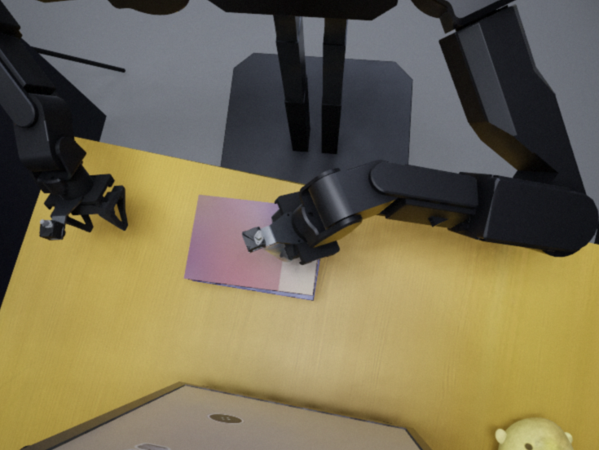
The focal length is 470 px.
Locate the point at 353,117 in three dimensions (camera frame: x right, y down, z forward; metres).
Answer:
(0.177, -0.353, 1.545)

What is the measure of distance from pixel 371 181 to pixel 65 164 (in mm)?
460

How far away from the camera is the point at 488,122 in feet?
2.017

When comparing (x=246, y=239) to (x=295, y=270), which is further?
(x=295, y=270)

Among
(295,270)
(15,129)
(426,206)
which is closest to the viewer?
(426,206)

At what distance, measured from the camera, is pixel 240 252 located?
0.867 metres

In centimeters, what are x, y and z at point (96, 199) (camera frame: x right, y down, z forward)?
(-32.4, -4.1, 75.2)

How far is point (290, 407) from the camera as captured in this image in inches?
30.20

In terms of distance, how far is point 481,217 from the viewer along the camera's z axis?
0.607 meters

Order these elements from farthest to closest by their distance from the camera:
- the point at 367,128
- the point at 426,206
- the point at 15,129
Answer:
the point at 367,128, the point at 15,129, the point at 426,206

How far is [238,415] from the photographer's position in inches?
25.34

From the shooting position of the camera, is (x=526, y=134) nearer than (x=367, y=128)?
Yes

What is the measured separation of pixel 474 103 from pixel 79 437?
1.945 ft

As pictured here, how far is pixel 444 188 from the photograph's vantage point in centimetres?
60.0

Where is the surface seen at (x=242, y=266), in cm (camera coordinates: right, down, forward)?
(-10.5, 7.7, 86.2)

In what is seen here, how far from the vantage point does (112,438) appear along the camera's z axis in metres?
0.455

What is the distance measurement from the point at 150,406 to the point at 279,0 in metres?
0.554

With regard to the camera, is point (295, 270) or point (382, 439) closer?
point (382, 439)

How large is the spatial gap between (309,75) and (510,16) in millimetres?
1060

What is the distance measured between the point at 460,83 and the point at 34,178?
648mm

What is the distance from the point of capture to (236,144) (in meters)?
1.545

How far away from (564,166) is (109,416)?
0.641 metres

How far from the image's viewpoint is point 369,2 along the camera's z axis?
23.88 inches
